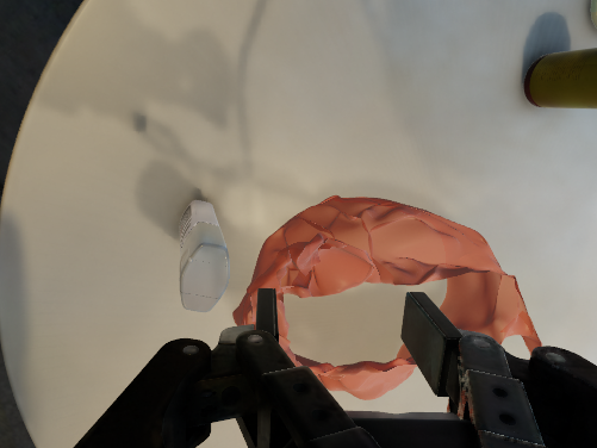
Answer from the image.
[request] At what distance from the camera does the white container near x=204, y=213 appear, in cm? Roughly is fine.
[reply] 31 centimetres.
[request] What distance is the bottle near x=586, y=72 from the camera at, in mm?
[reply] 343 millimetres.
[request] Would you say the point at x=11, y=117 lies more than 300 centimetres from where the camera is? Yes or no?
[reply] No.
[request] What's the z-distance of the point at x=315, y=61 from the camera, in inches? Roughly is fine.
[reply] 14 inches.
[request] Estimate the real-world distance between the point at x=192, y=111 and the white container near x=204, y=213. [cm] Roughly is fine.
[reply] 9 centimetres.
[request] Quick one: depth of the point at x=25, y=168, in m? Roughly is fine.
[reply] 0.31 metres.
